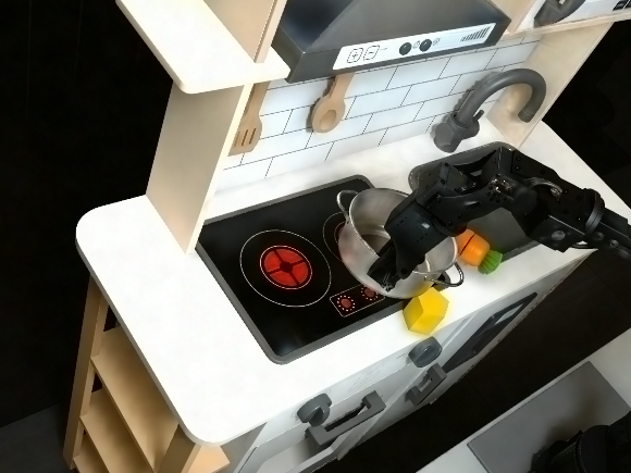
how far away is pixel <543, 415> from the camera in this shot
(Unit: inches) 36.7 inches
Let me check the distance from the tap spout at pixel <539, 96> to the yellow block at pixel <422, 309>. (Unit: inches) 16.4 inches
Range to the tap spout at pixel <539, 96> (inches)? 39.6 inches
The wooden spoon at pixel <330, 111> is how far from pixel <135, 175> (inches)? 33.5 inches
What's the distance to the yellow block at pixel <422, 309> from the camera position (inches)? 30.2 inches
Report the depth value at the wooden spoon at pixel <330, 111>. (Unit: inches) 31.6 inches
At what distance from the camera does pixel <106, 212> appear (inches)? 29.7 inches
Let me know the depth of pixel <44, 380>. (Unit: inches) 46.3 inches
